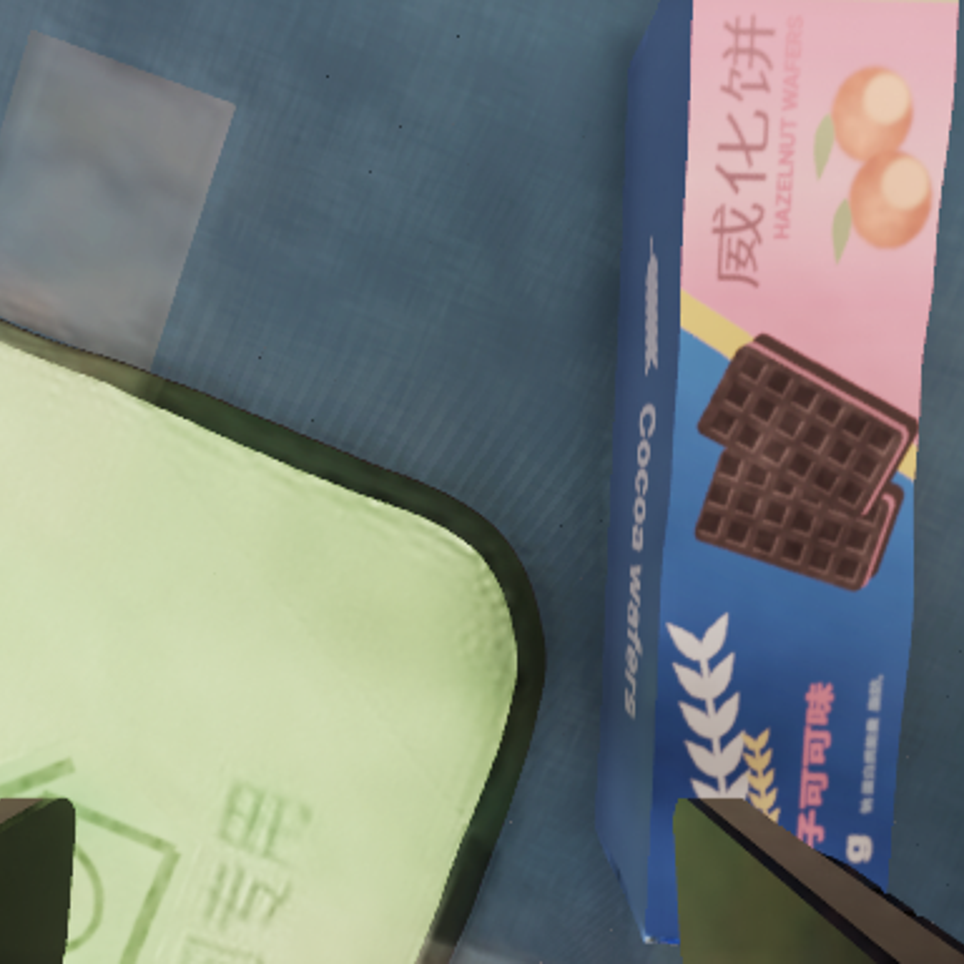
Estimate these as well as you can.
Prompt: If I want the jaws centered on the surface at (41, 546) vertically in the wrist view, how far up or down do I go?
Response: Up 1.7 inches

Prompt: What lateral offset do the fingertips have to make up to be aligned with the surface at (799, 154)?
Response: Right 3.1 inches

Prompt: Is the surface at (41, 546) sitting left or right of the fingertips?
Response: Left

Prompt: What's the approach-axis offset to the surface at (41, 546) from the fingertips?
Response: 3.3 inches

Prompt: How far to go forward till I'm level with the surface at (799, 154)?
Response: 1.2 inches

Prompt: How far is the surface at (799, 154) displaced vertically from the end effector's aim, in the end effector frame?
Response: Up 4.7 inches

